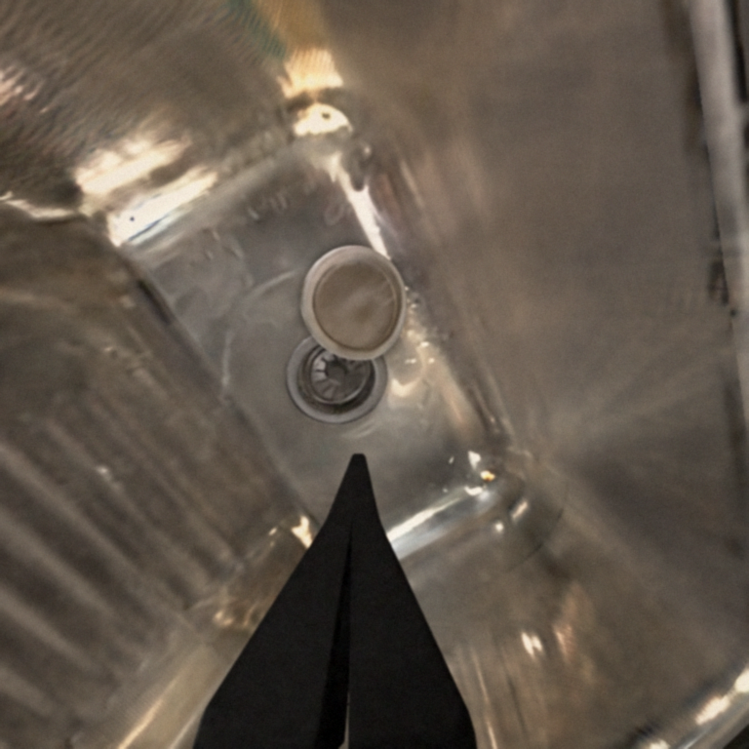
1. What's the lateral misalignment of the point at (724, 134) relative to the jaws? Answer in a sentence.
The lateral move that lines the hand up with the point at (724, 134) is 0.093 metres to the right.
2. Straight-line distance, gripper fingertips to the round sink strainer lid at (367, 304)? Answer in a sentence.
The Euclidean distance from the gripper fingertips to the round sink strainer lid at (367, 304) is 0.171 metres.
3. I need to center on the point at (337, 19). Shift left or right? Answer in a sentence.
From the hand's current position, the point at (337, 19) is to the left.
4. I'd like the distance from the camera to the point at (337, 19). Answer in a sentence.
Relative to the camera, the point at (337, 19) sits at a depth of 0.150 metres.
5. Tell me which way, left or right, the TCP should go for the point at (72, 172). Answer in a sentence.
With the gripper as reference, the point at (72, 172) sits to the left.
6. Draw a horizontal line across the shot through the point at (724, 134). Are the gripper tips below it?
Yes.
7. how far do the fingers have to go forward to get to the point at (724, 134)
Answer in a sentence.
Along where the gripper points, the separation between its tips and the point at (724, 134) is 0.026 metres.
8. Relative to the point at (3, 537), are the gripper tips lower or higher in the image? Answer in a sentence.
The gripper tips are higher in the image.
